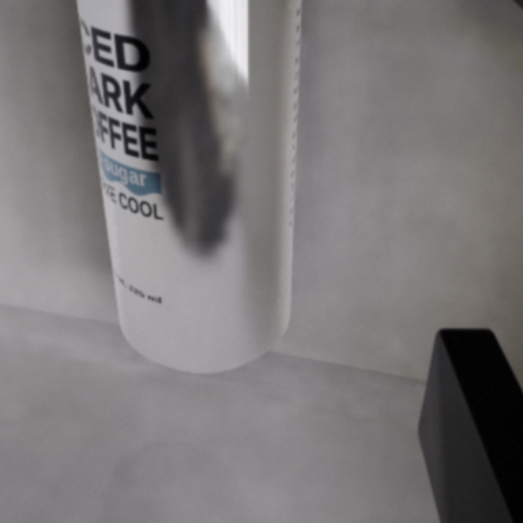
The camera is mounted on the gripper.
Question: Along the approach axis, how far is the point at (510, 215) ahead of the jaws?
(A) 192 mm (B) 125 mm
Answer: (B) 125 mm

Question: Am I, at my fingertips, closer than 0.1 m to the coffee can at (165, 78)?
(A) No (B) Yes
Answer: (B) Yes

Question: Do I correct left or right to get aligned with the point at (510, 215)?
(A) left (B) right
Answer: (B) right

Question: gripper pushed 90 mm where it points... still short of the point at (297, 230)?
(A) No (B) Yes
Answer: (B) Yes

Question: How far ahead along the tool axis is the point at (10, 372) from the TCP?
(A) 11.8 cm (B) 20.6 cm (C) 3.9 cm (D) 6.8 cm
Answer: (A) 11.8 cm

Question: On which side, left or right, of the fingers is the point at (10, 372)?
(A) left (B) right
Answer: (A) left

